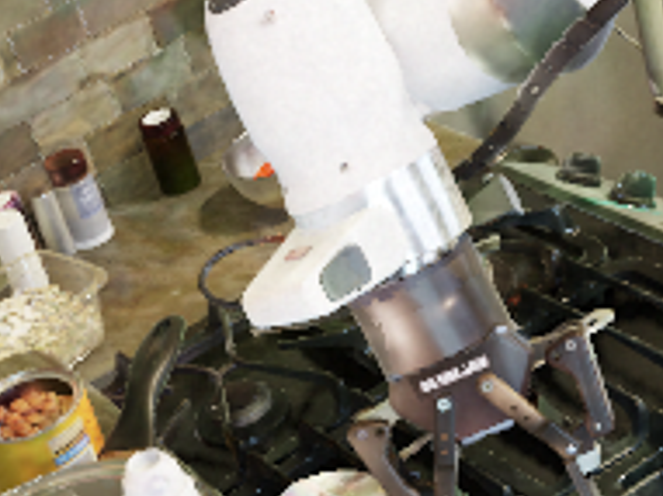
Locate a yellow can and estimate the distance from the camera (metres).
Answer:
[57,445], 1.211 metres

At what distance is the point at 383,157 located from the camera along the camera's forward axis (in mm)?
931

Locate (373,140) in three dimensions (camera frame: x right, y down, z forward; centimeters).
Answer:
(2.1, -5.5, 93.2)

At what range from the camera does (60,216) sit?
74.64 inches

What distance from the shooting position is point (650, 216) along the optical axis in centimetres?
170.0

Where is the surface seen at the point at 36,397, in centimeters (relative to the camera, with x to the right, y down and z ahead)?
(-20.9, 10.6, 126.4)

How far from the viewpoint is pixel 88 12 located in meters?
1.90

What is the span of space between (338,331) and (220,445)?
5.53 inches

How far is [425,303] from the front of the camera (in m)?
0.95

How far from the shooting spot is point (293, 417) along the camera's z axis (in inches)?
61.03

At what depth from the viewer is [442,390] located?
0.98 metres

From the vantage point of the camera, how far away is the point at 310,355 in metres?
1.63

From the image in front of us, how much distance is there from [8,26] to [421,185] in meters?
1.01
